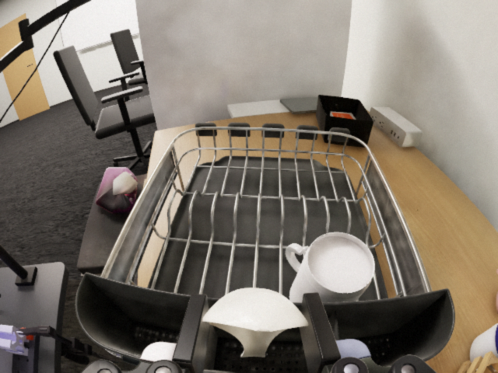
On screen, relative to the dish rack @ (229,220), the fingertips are lower.
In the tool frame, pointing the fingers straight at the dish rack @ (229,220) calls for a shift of 3.3 cm left and 5.9 cm down.
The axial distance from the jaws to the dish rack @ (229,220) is 24.9 cm.
